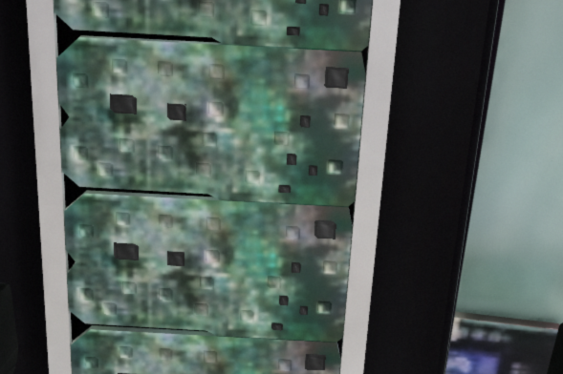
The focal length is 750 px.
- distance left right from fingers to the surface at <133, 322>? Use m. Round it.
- Left: 0.03 m
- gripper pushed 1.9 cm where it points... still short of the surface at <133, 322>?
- Yep
